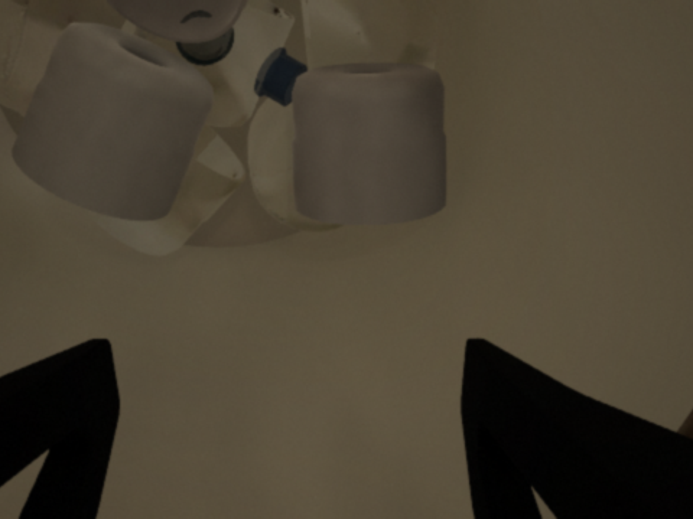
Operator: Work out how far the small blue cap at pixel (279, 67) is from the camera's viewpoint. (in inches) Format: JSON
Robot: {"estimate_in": 12.4}
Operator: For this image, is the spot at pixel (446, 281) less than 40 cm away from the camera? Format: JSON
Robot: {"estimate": true}
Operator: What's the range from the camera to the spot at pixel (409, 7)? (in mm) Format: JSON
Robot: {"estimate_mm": 299}
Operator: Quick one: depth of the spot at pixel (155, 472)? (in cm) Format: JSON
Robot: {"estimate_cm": 23.1}
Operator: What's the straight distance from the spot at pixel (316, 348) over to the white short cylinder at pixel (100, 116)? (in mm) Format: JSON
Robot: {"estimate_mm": 112}
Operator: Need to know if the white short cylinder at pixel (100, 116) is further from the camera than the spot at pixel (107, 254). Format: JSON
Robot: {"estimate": false}
